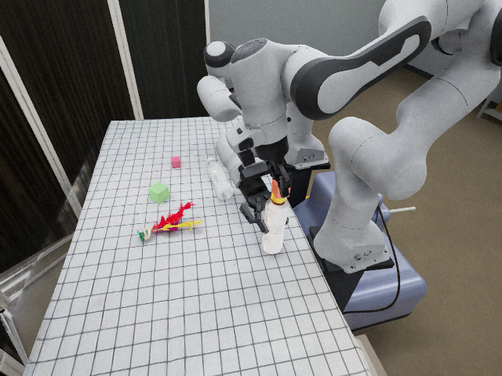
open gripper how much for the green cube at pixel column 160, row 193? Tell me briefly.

Approximately 77 millimeters.

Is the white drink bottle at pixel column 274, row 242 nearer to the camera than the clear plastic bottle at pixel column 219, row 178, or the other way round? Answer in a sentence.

The white drink bottle is closer.

